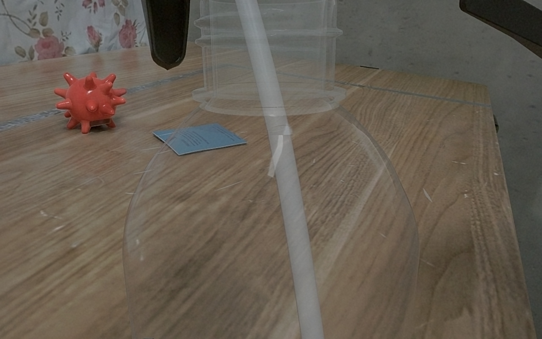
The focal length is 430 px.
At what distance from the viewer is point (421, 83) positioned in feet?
2.758

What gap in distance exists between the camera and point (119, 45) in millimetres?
935

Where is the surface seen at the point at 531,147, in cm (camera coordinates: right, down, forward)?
(54.8, -4.6, 90.1)

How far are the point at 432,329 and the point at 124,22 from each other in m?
0.915

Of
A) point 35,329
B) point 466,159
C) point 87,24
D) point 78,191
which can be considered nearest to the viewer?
point 35,329

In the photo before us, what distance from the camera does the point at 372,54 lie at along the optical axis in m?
0.970

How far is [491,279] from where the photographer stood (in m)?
0.259

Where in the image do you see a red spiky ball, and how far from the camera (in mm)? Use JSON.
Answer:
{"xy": [90, 90], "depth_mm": 422}

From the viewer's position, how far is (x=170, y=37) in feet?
0.426

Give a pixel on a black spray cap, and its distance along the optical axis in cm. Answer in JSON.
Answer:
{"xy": [166, 32], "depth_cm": 12.9}

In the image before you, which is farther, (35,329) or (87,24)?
(87,24)

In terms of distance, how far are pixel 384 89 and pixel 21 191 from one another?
1.995 feet

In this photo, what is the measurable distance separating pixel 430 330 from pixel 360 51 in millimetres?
850

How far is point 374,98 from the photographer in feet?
2.263

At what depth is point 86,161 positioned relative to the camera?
37.2cm

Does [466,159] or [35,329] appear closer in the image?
[35,329]

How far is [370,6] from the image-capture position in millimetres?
939

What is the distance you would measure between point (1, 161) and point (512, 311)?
0.388 metres

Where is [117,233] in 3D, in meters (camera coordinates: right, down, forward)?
(-0.098, 0.041, 0.272)
